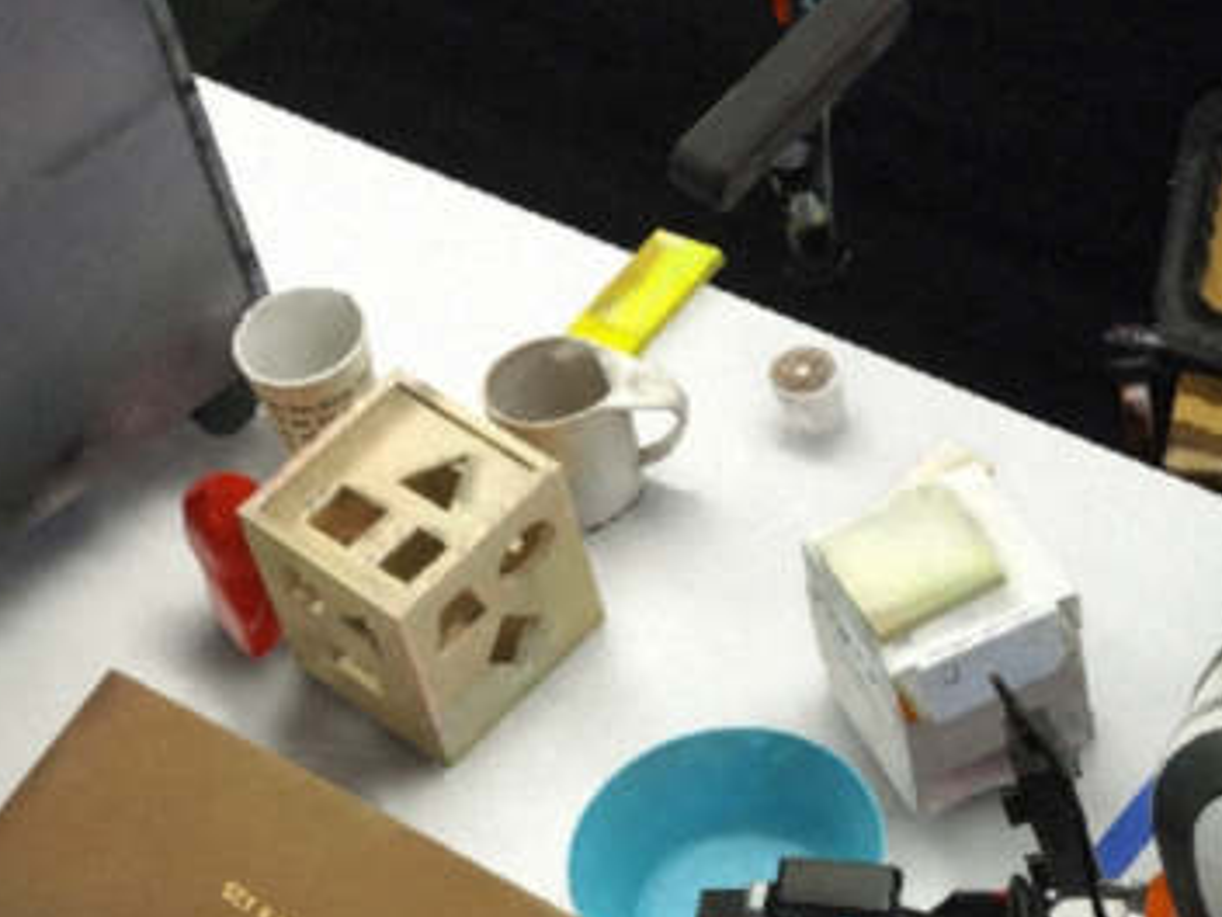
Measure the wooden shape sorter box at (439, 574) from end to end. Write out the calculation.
True size ~ 20.2 cm
Endpoints: (309, 444), (544, 680)
Apparent size = sqrt((544 - 309)**2 + (680 - 444)**2) = 333 px
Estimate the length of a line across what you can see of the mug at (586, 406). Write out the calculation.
True size ~ 11.4 cm
Endpoints: (532, 341), (645, 478)
Apparent size = sqrt((645 - 532)**2 + (478 - 341)**2) = 178 px
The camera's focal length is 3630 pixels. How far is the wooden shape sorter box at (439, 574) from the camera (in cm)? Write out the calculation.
Distance from the camera = focal length * true size / apparent size = 3630 * 20.2 / 333 = 220.2 cm
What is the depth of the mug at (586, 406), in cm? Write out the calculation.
Distance from the camera = focal length * true size / apparent size = 3630 * 11.4 / 178 = 232.5 cm
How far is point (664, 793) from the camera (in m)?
2.07
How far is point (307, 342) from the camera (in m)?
2.34
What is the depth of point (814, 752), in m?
2.04
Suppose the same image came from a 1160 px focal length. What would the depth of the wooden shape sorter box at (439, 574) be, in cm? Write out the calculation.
Distance from the camera = focal length * true size / apparent size = 1160 * 20.2 / 333 = 70.4 cm
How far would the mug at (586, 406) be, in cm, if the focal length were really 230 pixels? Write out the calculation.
Distance from the camera = focal length * true size / apparent size = 230 * 11.4 / 178 = 14.7 cm
